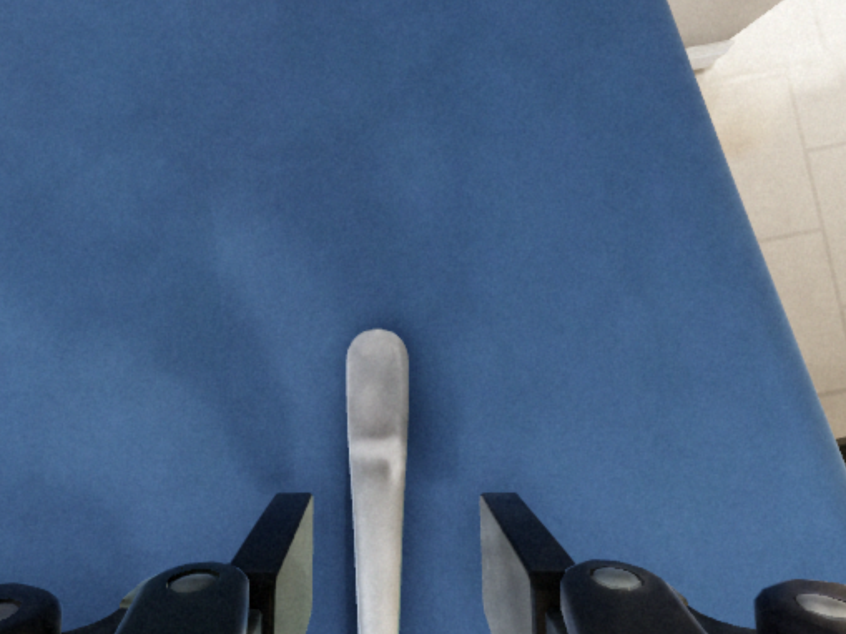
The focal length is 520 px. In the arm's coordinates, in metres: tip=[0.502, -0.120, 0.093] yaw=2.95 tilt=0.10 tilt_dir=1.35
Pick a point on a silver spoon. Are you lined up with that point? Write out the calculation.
Silver spoon: at (376, 596)
Where the gripper would land: (396, 518)
Gap right in the image ≈ -0.004 m
Gap up in the image ≈ -0.015 m
Image right, in the arm's axes = (cos(yaw), sin(yaw)) = (cos(2.95), sin(2.95)) = (-0.982, 0.190)
Image up, in the arm's axes = (-sin(yaw), cos(yaw)) = (-0.190, -0.982)
Move = gap right × image right + gap up × image up = -0.004 × (-0.982, 0.190) + (-0.015) × (-0.190, -0.982) = (0.007, 0.014) m
Goal = tip + move = (0.502, -0.120) + (0.007, 0.014) = (0.509, -0.106) m
Distance to move = √(0.007² + 0.014²) = 0.016 m
Lined up (within 0.02 m)? 0.016 < 0.02, so yes
